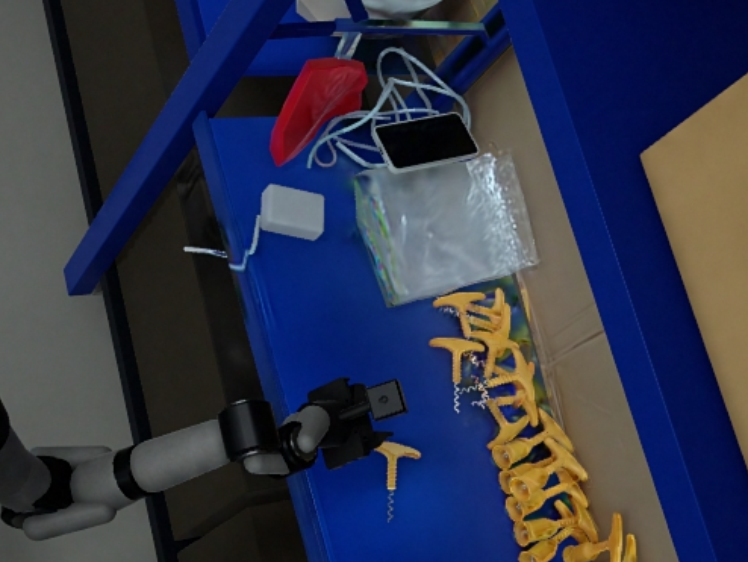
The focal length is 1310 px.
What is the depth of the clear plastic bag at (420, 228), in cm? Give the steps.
Actual size ≈ 25.2 cm
Opposite edges: (363, 242), (525, 203)
Apparent size = √((525 − 363)² + (242 − 203)²) = 167 px
Depth = focal length × actual size / apparent size = 1310 × 25.2 / 167 = 197.7 cm
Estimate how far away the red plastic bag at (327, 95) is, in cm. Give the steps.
Actual size ≈ 14.8 cm
Opposite edges: (299, 152), (345, 59)
Apparent size = √((345 − 299)² + (152 − 59)²) = 104 px
Depth = focal length × actual size / apparent size = 1310 × 14.8 / 104 = 186.4 cm
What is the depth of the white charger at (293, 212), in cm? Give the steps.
Actual size ≈ 8.7 cm
Opposite edges: (262, 206), (323, 218)
Apparent size = √((323 − 262)² + (218 − 206)²) = 62 px
Depth = focal length × actual size / apparent size = 1310 × 8.7 / 62 = 183.8 cm
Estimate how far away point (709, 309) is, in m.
1.116
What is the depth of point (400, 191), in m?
1.904
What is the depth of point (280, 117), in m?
1.824
